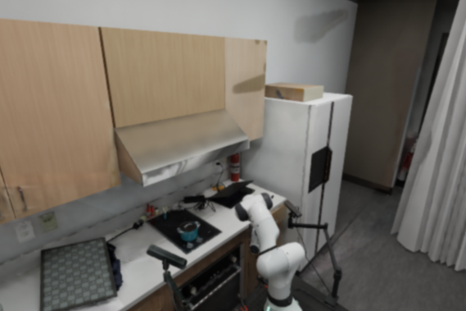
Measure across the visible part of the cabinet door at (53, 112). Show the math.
Actual span ≈ 76.1 cm
Edge pixels: (24, 20), (80, 197)
Apparent span = √((80 − 24)² + (197 − 20)²) = 186 px
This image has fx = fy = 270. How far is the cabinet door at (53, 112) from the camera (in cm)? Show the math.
Distance from the camera = focal length × actual span / apparent span = 270 × 76.1 / 186 = 110.5 cm
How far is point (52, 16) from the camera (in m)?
1.309
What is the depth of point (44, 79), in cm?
106.5
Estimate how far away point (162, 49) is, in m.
1.410
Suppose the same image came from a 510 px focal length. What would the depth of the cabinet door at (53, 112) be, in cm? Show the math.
Distance from the camera = focal length × actual span / apparent span = 510 × 76.1 / 186 = 208.7 cm
